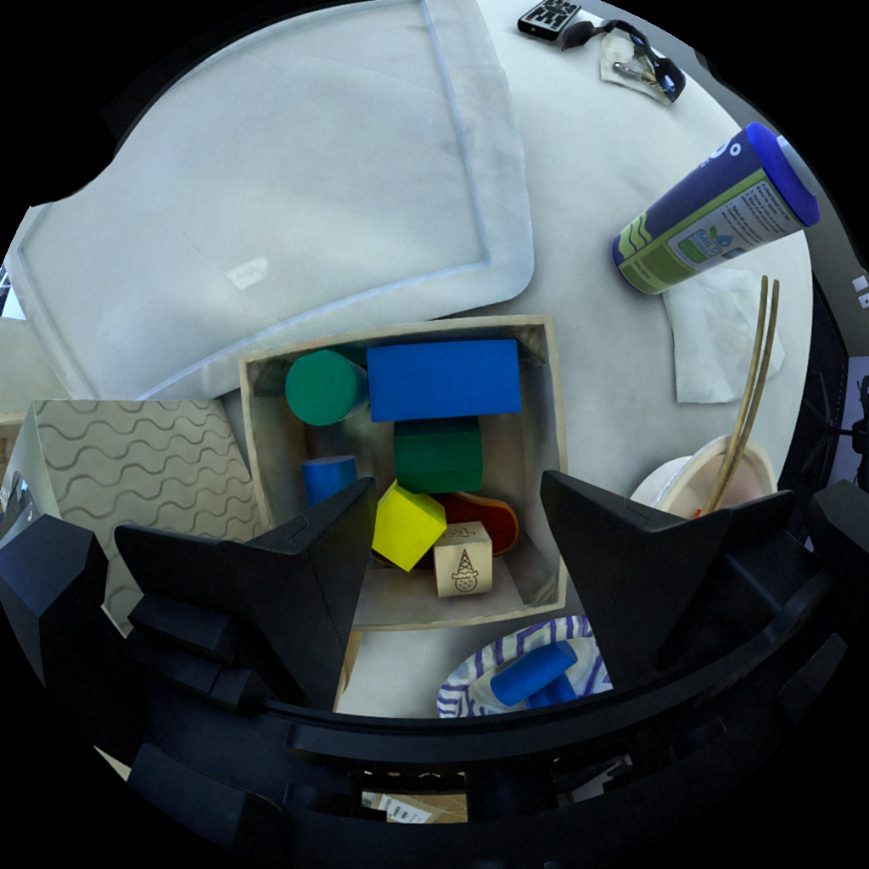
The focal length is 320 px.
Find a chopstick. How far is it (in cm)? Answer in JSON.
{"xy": [737, 434], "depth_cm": 11.4}
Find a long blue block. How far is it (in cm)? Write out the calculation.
Location: (416, 392)
Opposite edges: (368, 385), (519, 374)
Size in pixels = √((519 - 368)² + (385 - 374)²) = 151 px
Physical size ≈ 5.9 cm
Depth = focal length · physical size / size in pixels = 320 · 5.9 / 151 = 12.5 cm
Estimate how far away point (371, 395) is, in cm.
12.1
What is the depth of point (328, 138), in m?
0.095
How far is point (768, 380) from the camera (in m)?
0.180
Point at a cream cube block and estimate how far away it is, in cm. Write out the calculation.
Location: (453, 564)
Opposite edges: (434, 561), (492, 555)
Size in pixels = √((492 - 434)² + (561 - 555)²) = 58 px
Physical size ≈ 2.7 cm
Depth = focal length · physical size / size in pixels = 320 · 2.7 / 58 = 14.9 cm
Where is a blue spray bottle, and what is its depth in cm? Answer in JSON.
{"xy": [731, 227], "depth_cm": 7.5}
